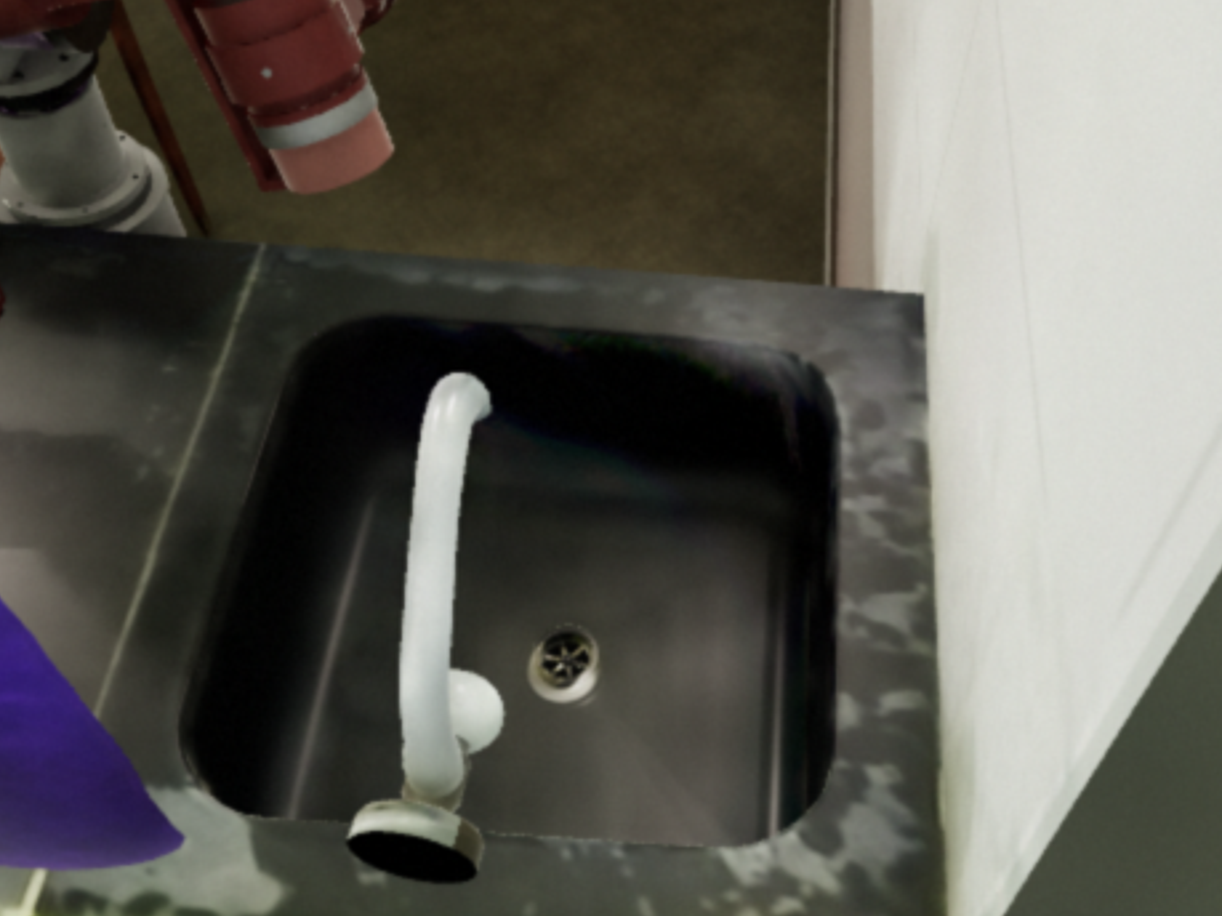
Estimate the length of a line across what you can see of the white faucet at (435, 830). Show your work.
Physical size ≈ 6.1 cm
Edge pixels: (402, 787), (471, 878)
Apparent size = sqrt((471 - 402)^2 + (878 - 787)^2) = 114 px
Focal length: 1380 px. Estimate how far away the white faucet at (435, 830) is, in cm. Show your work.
Depth = focal length * physical size / apparent size = 1380 * 6.1 / 114 = 73.8 cm
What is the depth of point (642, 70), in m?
2.68
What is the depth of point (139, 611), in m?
0.98
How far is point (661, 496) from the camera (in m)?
1.30
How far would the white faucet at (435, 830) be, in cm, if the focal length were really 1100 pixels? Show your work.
Depth = focal length * physical size / apparent size = 1100 * 6.1 / 114 = 58.9 cm
